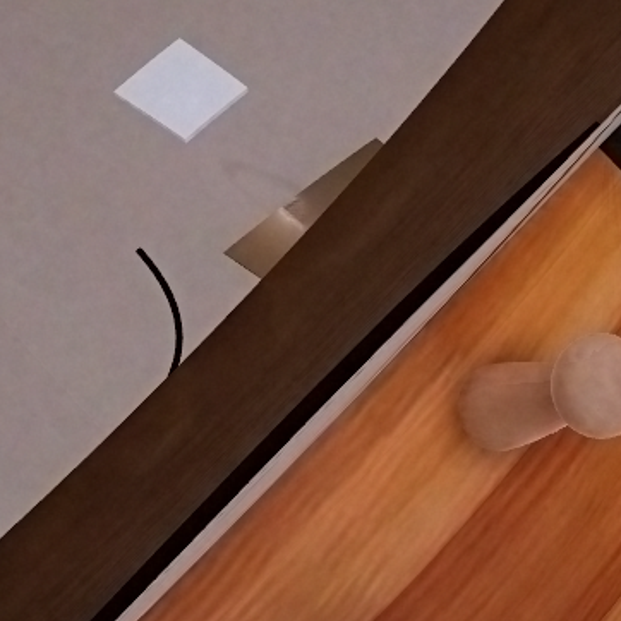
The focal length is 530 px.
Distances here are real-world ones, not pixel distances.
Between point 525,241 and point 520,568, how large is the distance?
9.6cm

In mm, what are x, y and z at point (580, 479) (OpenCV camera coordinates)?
(80, 46, 137)

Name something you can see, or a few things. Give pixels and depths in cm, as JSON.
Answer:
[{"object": "wooden pin", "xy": [604, 405], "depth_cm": 8.3}]

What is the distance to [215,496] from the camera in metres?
0.129

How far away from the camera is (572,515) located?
0.134 m

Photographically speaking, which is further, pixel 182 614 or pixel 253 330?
pixel 182 614

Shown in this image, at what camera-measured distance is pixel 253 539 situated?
0.417 feet

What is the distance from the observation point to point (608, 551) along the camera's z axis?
132 millimetres

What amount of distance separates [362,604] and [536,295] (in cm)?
10.1

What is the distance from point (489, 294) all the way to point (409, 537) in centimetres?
7.2

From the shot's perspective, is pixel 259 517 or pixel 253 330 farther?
pixel 259 517

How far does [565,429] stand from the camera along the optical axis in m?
0.140

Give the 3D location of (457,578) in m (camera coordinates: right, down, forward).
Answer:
(0.041, 0.071, 0.128)

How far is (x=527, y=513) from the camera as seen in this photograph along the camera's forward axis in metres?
0.133

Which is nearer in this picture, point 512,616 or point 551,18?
point 551,18

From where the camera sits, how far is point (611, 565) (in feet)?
0.429

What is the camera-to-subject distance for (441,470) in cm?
13.5

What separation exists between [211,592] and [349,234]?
5.02 inches
